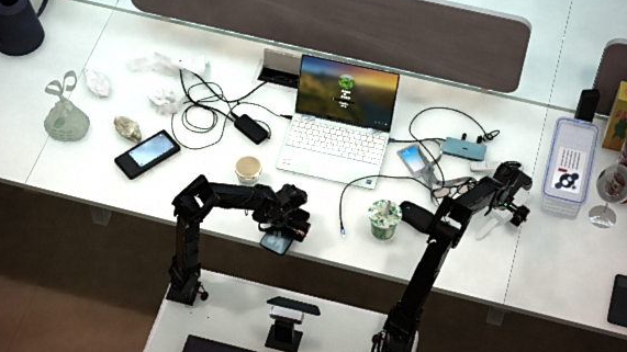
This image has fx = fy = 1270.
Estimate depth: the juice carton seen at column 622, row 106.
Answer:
The juice carton seen at column 622, row 106 sits 3.63 metres from the camera.
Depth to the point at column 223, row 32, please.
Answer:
Along the camera's viewing axis, the point at column 223, row 32 is 4.06 metres out.
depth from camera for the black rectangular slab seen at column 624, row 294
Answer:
The depth of the black rectangular slab seen at column 624, row 294 is 3.50 metres.
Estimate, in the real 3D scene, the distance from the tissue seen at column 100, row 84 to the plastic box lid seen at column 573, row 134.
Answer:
Measured point to point, the tissue seen at column 100, row 84 and the plastic box lid seen at column 573, row 134 are 1.43 metres apart.
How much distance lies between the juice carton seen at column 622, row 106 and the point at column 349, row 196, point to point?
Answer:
The segment joining the juice carton seen at column 622, row 106 and the point at column 349, row 196 has a length of 0.82 metres.
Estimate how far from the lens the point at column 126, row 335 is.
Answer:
The point at column 126, row 335 sits 4.25 metres from the camera.
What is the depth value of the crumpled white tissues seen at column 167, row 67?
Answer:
The crumpled white tissues seen at column 167, row 67 has a depth from the camera of 3.92 metres.
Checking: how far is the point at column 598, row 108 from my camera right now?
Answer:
Measured from the camera, the point at column 598, row 108 is 3.82 metres away.
